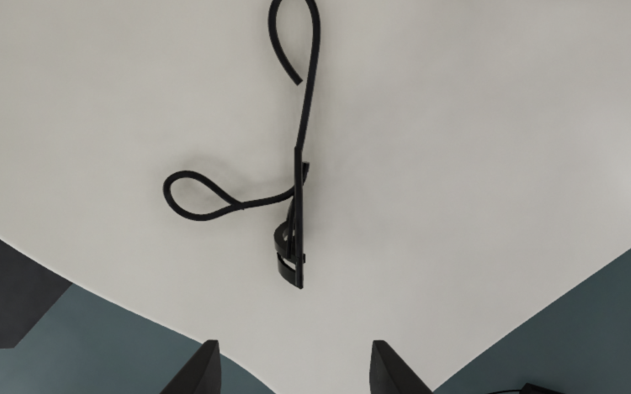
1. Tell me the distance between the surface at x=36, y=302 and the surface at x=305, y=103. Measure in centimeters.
About 85.9 centimeters
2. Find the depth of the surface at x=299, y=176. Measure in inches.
About 6.1 inches
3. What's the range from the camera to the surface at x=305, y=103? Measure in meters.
About 0.157 meters
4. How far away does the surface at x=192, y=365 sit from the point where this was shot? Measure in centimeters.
About 9.5 centimeters
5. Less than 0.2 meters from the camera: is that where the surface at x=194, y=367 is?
Yes
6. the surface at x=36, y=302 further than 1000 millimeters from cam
No
